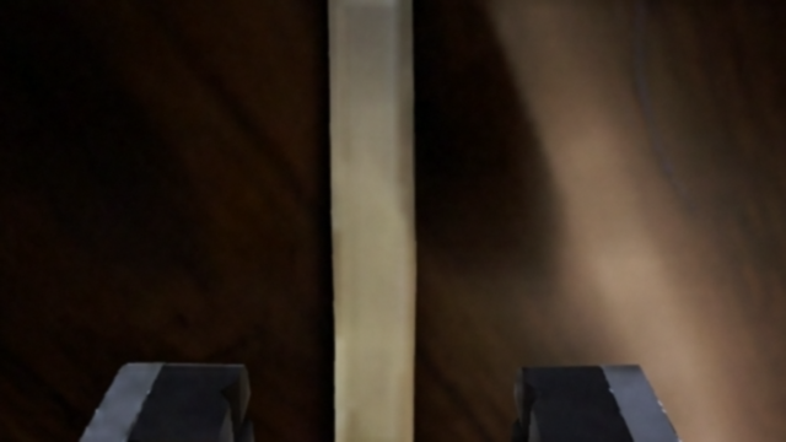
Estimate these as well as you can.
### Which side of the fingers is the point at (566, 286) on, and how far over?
Estimate: 2.7 cm right.

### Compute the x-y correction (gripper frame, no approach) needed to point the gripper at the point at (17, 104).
Needs 4.6 cm left and 3.6 cm up to point at the point at (17, 104).

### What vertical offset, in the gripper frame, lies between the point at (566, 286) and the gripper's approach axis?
Estimate: 0.8 cm up.

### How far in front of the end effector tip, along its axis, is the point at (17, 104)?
1.4 cm more.

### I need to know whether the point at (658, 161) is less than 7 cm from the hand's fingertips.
Yes

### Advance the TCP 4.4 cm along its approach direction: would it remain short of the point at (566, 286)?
No

